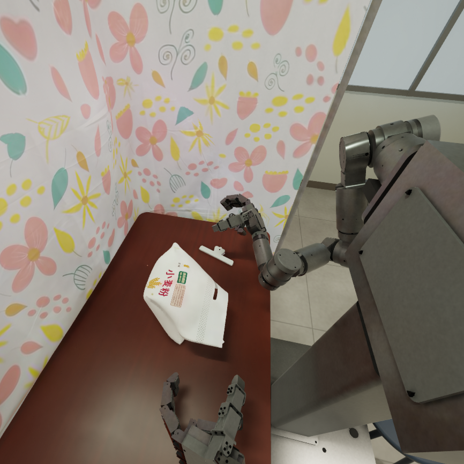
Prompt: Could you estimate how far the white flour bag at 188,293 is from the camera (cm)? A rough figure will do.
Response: 60

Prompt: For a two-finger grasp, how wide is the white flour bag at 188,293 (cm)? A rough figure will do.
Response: 27

